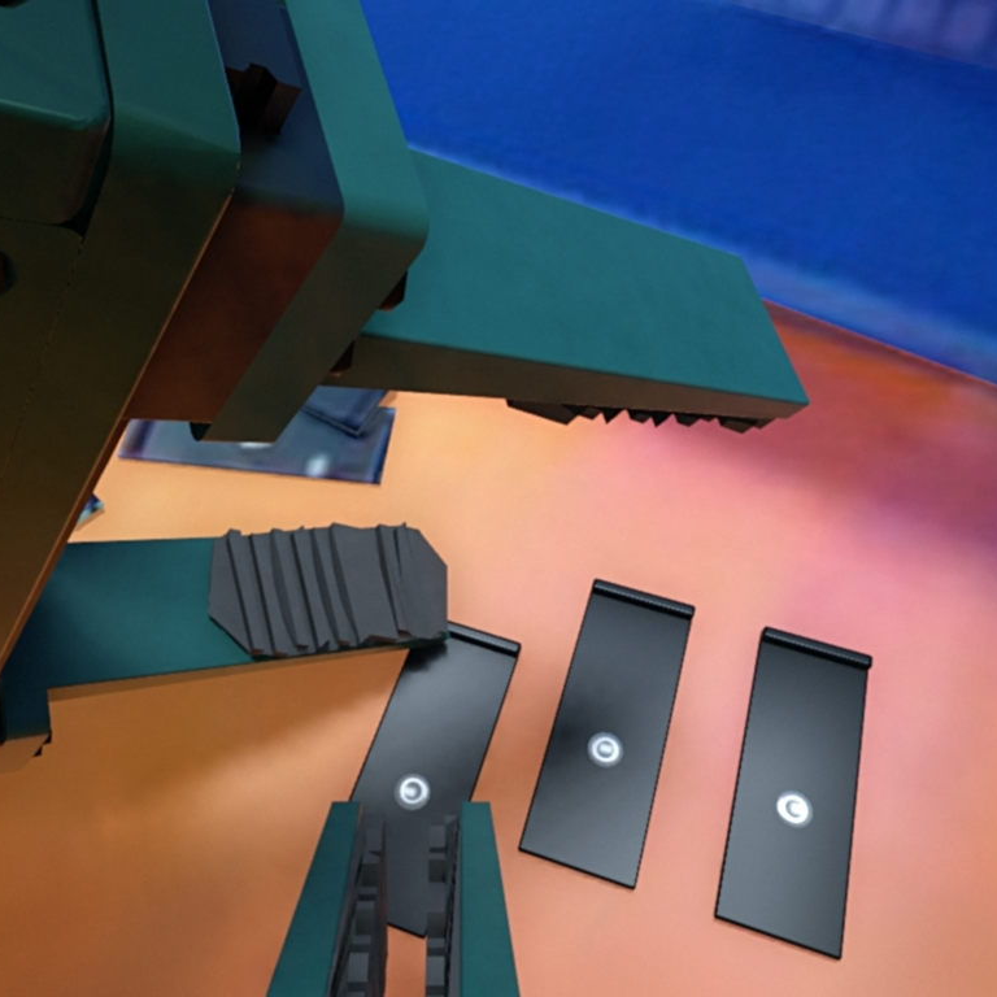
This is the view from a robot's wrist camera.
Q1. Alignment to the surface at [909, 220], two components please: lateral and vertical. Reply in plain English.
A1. To line the gripper up with the surface at [909, 220], it should move 0.118 metres right and 0.093 metres up.

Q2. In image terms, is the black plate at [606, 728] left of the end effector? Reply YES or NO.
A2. NO

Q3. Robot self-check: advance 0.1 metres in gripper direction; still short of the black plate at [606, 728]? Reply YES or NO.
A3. NO

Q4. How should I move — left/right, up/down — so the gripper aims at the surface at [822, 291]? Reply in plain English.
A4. Along its own axes, the gripper should go toward the surface at [822, 291] by 0.097 metres right and 0.076 metres up.

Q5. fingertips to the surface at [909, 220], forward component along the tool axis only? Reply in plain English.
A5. Looking down the gripper's axis, the fingertips are behind the surface at [909, 220] by 0.127 metres.

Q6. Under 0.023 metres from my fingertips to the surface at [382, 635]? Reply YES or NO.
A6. NO

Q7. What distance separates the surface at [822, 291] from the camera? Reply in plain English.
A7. The depth of the surface at [822, 291] is 0.226 metres.

